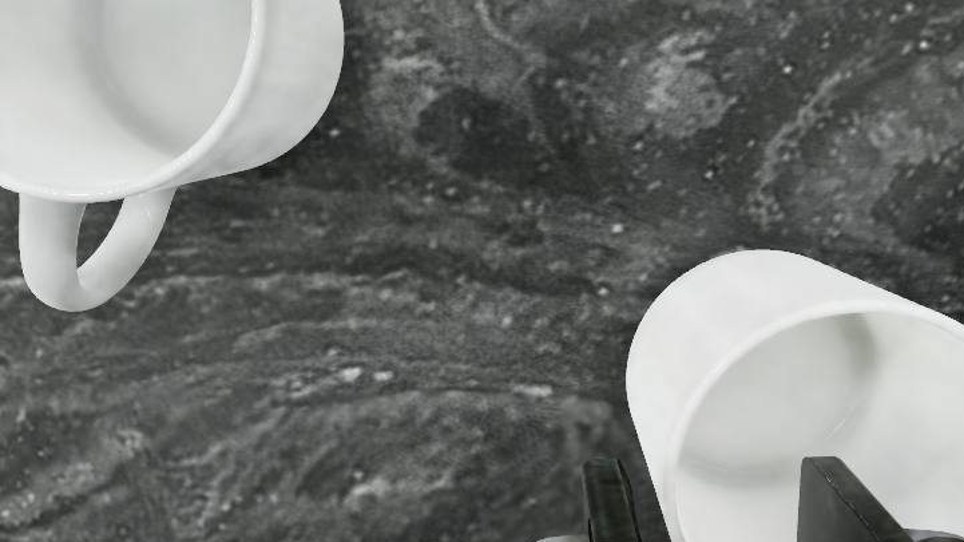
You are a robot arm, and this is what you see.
1. The spot at pixel (740, 494) is to the right of the end effector, true?
yes
2. How much approach distance remains between the fingertips and the spot at pixel (20, 387)?
10.0 centimeters
3. How far must the fingertips go to be at the spot at pixel (119, 36)?
20.1 centimeters
4. Is the spot at pixel (20, 387) further left than the gripper is?
yes
5. Report the distance the spot at pixel (740, 494) lies ahead of the fingertips along the gripper's heading.
8.4 centimeters
